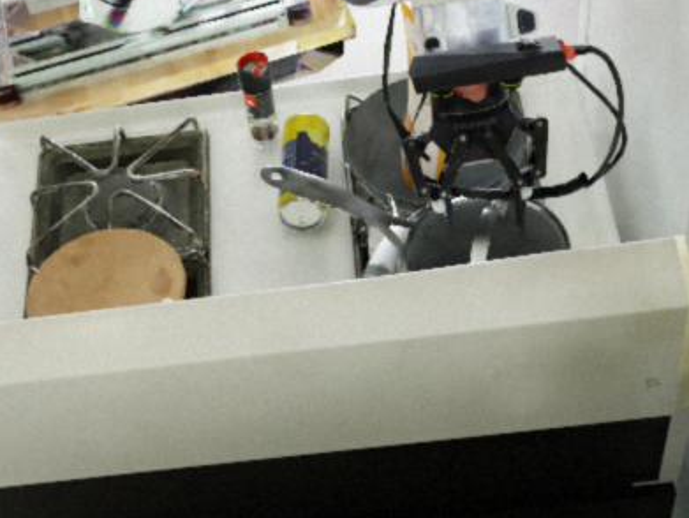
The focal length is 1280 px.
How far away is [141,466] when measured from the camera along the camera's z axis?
119.2 centimetres

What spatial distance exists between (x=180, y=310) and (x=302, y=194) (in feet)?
0.942

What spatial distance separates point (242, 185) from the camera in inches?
61.80

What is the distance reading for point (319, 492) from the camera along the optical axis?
1251mm

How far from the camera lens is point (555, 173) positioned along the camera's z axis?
153.7 cm

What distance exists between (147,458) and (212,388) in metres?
0.126

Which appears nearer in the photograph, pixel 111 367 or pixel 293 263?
pixel 111 367

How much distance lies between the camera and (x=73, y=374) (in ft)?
3.552

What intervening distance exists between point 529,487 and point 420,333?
281 mm

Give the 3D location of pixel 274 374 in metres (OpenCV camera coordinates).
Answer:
(-0.061, 0.099, 1.100)

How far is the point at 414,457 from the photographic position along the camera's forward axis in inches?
47.78

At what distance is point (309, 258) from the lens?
1.484m

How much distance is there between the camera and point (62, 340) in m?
1.094

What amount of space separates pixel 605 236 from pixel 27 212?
27.44 inches

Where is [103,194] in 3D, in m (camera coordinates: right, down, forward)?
(-0.299, -0.080, 1.581)

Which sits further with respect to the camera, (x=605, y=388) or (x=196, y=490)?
(x=196, y=490)

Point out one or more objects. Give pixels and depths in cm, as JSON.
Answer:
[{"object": "grate", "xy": [196, 127], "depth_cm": 162.4}, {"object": "pepper grinder", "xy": [258, 78], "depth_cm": 153.1}]
